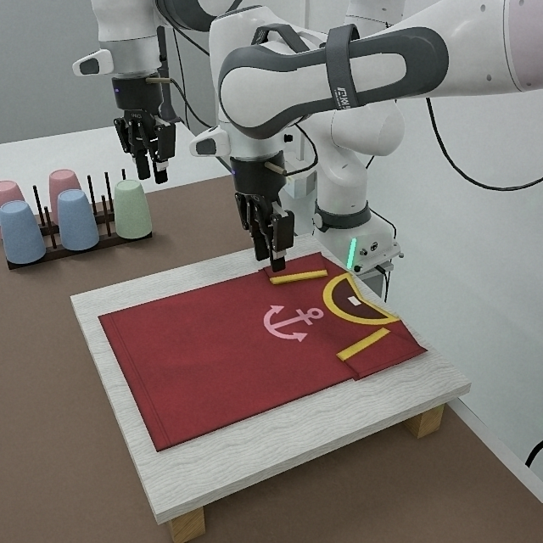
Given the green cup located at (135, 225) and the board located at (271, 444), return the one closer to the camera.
the board

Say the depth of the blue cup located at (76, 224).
1241 mm

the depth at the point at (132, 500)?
810 mm

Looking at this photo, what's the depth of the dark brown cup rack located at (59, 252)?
1278 mm

